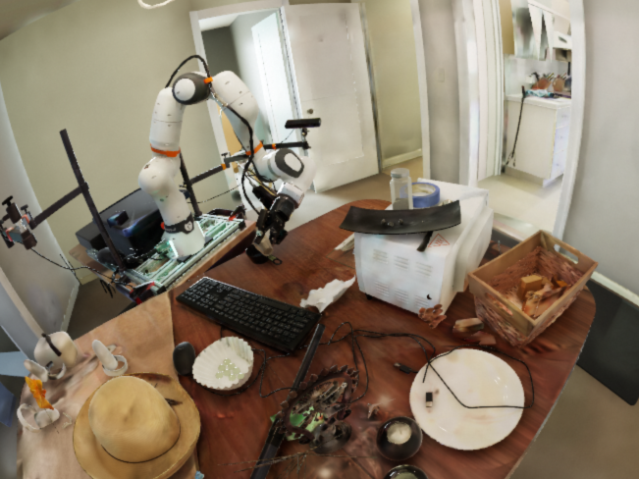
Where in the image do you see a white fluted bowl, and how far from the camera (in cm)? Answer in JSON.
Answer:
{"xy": [239, 354], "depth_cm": 68.8}

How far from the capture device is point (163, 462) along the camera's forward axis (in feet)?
1.409

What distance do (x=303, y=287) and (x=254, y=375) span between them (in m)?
0.310

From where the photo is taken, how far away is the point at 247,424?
1.749 feet

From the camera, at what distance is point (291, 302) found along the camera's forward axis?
2.727ft

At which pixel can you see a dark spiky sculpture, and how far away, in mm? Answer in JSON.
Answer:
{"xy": [328, 426], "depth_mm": 458}

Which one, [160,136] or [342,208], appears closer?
[160,136]

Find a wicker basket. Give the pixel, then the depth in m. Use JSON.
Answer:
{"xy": [492, 282], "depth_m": 0.654}

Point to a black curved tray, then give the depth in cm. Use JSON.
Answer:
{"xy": [453, 214], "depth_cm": 61.1}

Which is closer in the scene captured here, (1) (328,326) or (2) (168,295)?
(1) (328,326)

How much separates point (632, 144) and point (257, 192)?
196.3 cm

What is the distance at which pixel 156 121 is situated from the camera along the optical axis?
87.6 cm

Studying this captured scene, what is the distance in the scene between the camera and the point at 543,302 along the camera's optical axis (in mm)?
582

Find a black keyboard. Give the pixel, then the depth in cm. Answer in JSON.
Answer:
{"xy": [284, 328], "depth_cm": 72.3}

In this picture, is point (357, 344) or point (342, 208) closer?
point (357, 344)

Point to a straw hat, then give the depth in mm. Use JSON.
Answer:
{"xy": [141, 414], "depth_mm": 432}

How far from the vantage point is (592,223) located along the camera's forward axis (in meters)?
1.454

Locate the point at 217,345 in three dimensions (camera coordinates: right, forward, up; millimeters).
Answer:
(-247, 693, -252)

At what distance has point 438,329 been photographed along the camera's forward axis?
66.0 centimetres

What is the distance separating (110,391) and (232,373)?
28.1 centimetres

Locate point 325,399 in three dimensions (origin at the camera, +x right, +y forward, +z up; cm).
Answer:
(0.6, 40.7, -23.0)

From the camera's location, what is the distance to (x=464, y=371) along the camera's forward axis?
0.541 metres

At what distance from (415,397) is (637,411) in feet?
4.726
